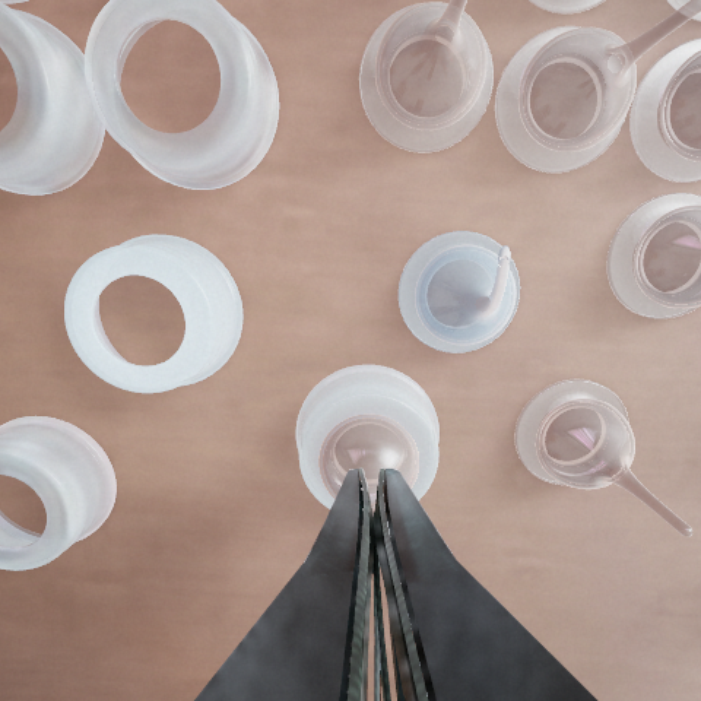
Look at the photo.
- In this picture, how far from the camera is the clear teat at x=695, y=86?
- In camera coordinates, the clear teat at x=695, y=86 has a depth of 10.4cm.
- If you want to line up with the clear teat at x=695, y=86, is it a left or a right move?
- In this image, the clear teat at x=695, y=86 sits on the gripper's right.
- Figure out the distance from the fingertips to the white collar ring at x=216, y=292.
- The gap between the jaw tips and the white collar ring at x=216, y=292 is about 6.5cm.
